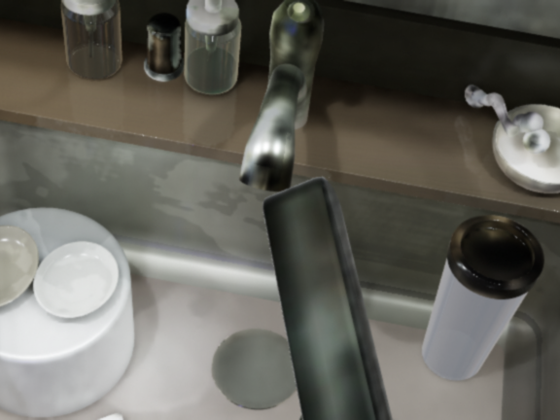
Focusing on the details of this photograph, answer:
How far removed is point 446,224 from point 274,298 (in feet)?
0.805

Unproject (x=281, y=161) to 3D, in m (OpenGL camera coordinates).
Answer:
(0.001, 0.044, -0.979)

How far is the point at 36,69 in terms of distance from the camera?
124.4 centimetres

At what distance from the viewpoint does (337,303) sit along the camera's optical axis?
0.480m

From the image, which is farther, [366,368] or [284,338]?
[284,338]

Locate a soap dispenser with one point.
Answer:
(93, 61)

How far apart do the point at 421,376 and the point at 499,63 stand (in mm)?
386

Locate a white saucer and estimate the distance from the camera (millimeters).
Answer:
[92, 273], 1181 millimeters

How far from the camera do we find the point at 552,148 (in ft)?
4.047

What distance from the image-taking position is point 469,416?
1268mm

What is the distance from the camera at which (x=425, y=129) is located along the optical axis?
48.78 inches

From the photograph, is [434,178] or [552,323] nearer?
[434,178]

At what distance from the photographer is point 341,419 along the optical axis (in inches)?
17.84

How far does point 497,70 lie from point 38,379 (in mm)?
621

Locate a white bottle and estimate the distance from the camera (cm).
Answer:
[478, 265], 113.5 cm

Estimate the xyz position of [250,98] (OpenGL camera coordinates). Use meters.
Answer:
(-0.035, 0.130, -1.245)

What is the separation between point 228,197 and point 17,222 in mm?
248

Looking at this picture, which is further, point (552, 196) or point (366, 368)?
point (552, 196)

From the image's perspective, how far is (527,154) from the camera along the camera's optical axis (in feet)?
4.019

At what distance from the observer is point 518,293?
111.8cm
